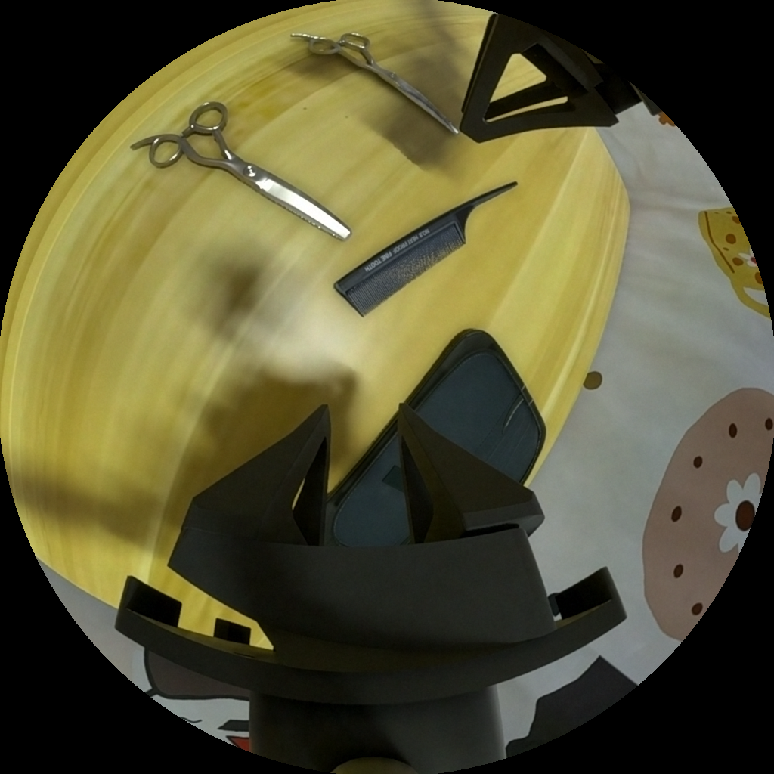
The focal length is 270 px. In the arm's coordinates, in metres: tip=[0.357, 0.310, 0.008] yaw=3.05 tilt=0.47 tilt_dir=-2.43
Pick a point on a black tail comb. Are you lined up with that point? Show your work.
Black tail comb: pixel (410, 244)
Going straight down, the gripper lands at: (338, 387)
Offset right in the image ≈ 0.046 m
Offset up in the image ≈ 0.090 m
Image right, in the arm's axes = (cos(yaw), sin(yaw)) = (cos(3.05), sin(3.05)) = (-0.996, 0.091)
Image up, in the arm's axes = (-sin(yaw), cos(yaw)) = (-0.091, -0.996)
Move = offset right × image right + offset up × image up = 0.046 × (-0.996, 0.091) + 0.090 × (-0.091, -0.996) = (-0.054, -0.085) m
Target = tip + move = (0.357, 0.310) + (-0.054, -0.085) = (0.303, 0.225) m
Length of the move = √((-0.054)² + (-0.085)²) = 0.101 m
Lined up (within 0.02 m)? 0.101 ≥ 0.02, so no
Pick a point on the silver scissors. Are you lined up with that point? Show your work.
Silver scissors: pixel (415, 94)
Going straight down, the gripper lands at: (338, 387)
Offset right in the image ≈ 0.053 m
Offset up in the image ≈ 0.230 m
Image right, in the arm's axes = (cos(yaw), sin(yaw)) = (cos(3.05), sin(3.05)) = (-0.996, 0.091)
Image up, in the arm's axes = (-sin(yaw), cos(yaw)) = (-0.091, -0.996)
Move = offset right × image right + offset up × image up = 0.053 × (-0.996, 0.091) + 0.230 × (-0.091, -0.996) = (-0.074, -0.224) m
Target = tip + move = (0.357, 0.310) + (-0.074, -0.224) = (0.283, 0.086) m
Length of the move = √((-0.074)² + (-0.224)²) = 0.236 m
Lined up (within 0.02 m)? 0.236 ≥ 0.02, so no
